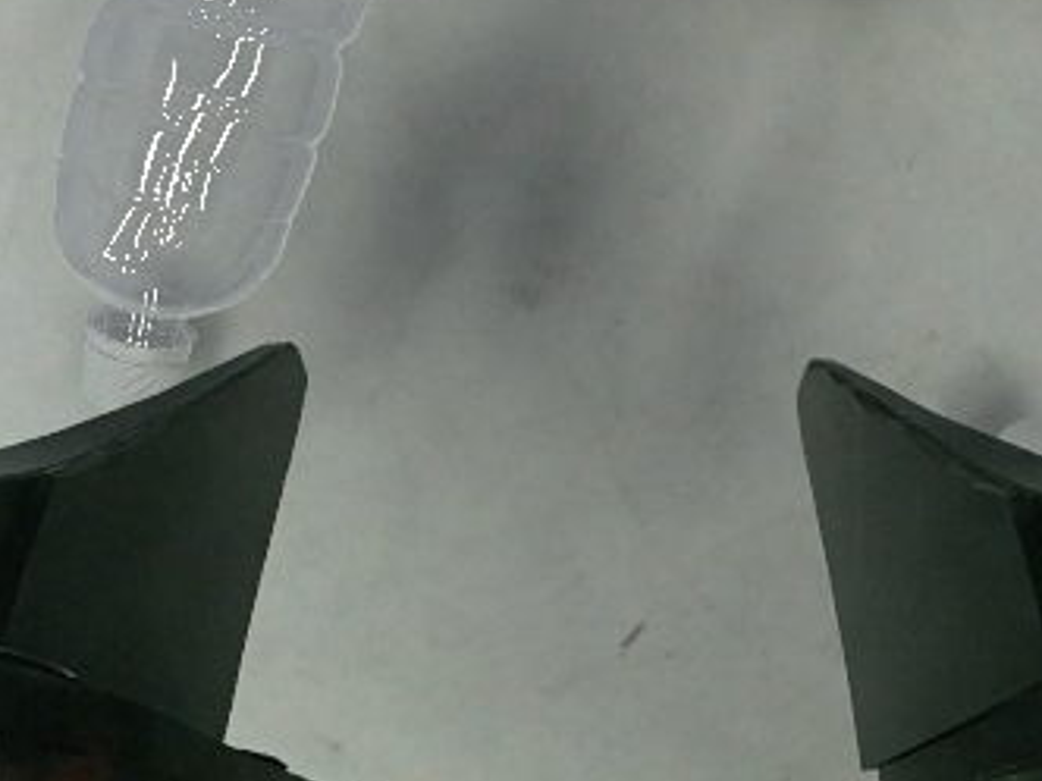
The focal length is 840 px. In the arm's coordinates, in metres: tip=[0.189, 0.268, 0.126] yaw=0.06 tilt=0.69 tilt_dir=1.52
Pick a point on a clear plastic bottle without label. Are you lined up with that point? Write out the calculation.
Clear plastic bottle without label: at (202, 142)
Where the gripper would land, going straight down: (526, 254)
Gap right in the image: about -0.077 m
Gap up in the image: about 0.038 m
Image right, in the arm's axes = (cos(yaw), sin(yaw)) = (cos(0.06), sin(0.06)) = (0.998, 0.060)
Image up, in the arm's axes = (-sin(yaw), cos(yaw)) = (-0.060, 0.998)
Move = gap right * image right + gap up * image up = -0.077 * (0.998, 0.060) + 0.038 * (-0.060, 0.998) = (-0.079, 0.033) m
New position = tip + move = (0.189, 0.268) + (-0.079, 0.033) = (0.110, 0.301) m
Distance to move = sqrt((-0.079)^2 + 0.033^2) = 0.086 m
Lined up (within 0.02 m)? 0.086 >= 0.02, so no
